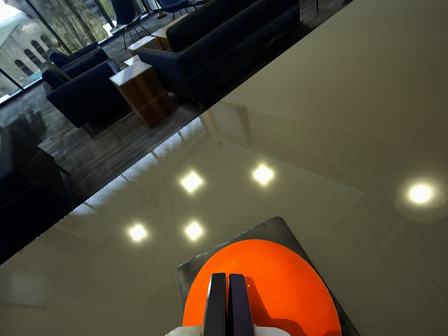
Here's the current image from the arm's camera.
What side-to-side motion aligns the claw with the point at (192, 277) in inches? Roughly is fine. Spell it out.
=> one inch to the left
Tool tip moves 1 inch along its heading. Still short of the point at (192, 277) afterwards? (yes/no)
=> yes
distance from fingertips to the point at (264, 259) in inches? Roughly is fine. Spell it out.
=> one inch
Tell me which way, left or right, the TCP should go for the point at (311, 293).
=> right
